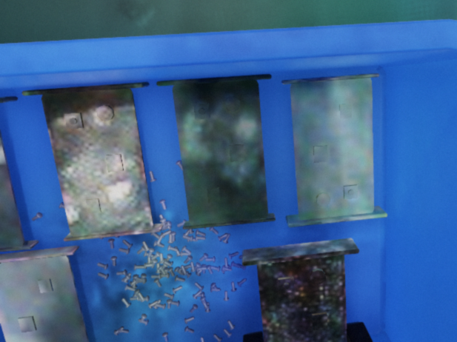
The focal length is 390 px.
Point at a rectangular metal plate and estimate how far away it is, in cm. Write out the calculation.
Pixel: (331, 108)
Edge pixels: (328, 76), (336, 222)
Apparent size = √((336 − 328)² + (222 − 76)²) = 146 px
Physical size ≈ 6.4 cm
Depth = focal length × physical size / apparent size = 390 × 6.4 / 146 = 17.1 cm
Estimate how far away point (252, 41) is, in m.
0.102
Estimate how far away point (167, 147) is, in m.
0.171
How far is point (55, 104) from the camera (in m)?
0.154
